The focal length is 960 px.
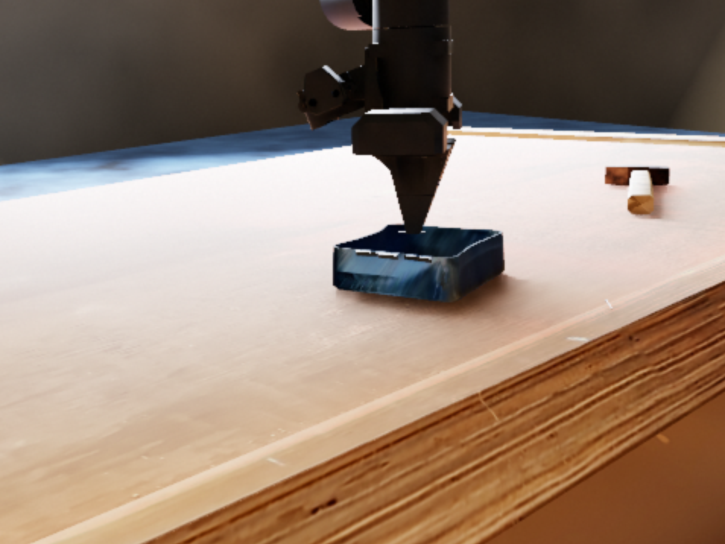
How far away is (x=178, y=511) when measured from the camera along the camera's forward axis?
1.303 ft

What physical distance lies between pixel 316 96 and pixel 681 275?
12.11 inches

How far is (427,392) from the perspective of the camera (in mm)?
525

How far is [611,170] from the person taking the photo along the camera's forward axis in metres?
1.189

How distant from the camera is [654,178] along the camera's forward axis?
1173 millimetres

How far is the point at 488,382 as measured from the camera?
1.768 feet

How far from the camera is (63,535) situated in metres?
0.378

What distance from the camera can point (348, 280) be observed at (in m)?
0.744

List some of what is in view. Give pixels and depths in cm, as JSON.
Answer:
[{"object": "hammer", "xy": [628, 175], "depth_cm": 117.9}, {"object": "blue nail tray", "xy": [357, 268], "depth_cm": 73.7}]

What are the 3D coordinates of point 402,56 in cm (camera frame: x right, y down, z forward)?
(2.7, -15.5, 68.9)

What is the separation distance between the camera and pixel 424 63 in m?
0.690

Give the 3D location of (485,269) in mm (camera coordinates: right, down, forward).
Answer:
(92, -2, 753)
